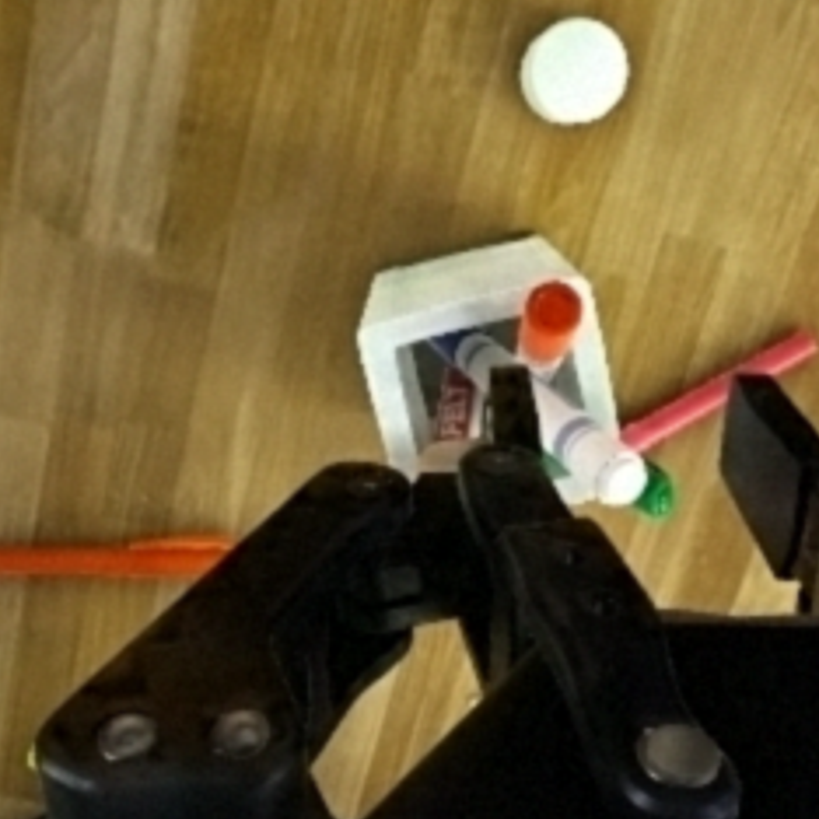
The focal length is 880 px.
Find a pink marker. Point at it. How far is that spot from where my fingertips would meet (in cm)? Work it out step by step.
Where the fingertips would meet: at (627, 412), depth ≈ 17.1 cm
Pink marker: at (712, 393), depth ≈ 34.9 cm
Ahead = object depth - fingertip depth = 34.9 - 17.1 = 17.8 cm
Right of the fingertips ≈ 6.9 cm
Down from the fingertips ≈ 0.2 cm
Total distance = sqrt(ahead^2 + right^2 + down^2) = sqrt(17.8^2 + 6.9^2 + 0.2^2) = 19.1 cm
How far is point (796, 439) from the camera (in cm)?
14.0
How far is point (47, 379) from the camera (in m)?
0.348
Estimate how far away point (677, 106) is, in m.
0.330
